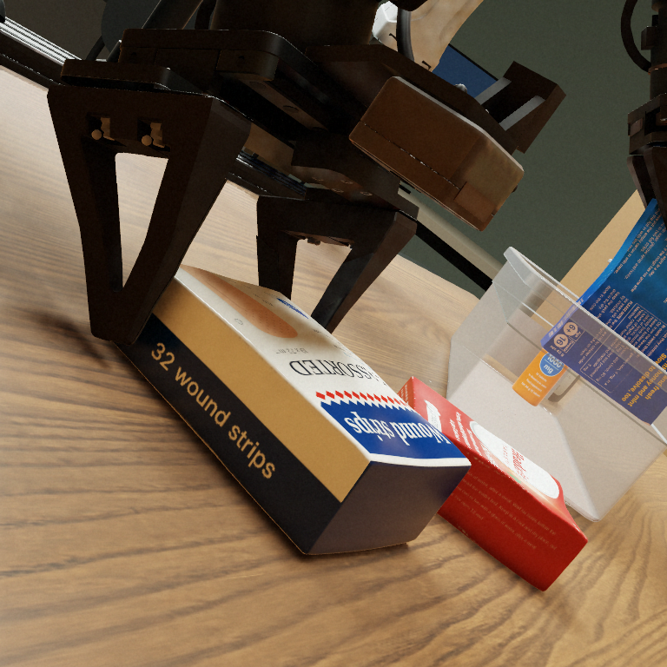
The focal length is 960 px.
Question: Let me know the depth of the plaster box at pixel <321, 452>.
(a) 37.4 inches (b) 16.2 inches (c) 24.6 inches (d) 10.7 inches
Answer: d

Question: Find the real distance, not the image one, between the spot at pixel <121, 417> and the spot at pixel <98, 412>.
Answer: 0.3 inches

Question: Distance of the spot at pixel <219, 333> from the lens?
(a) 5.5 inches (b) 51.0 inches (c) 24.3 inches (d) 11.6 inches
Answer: d

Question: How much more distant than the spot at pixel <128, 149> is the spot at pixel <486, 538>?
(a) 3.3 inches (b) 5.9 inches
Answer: a

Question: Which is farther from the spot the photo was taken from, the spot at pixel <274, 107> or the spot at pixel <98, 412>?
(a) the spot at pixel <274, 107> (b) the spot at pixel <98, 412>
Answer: a

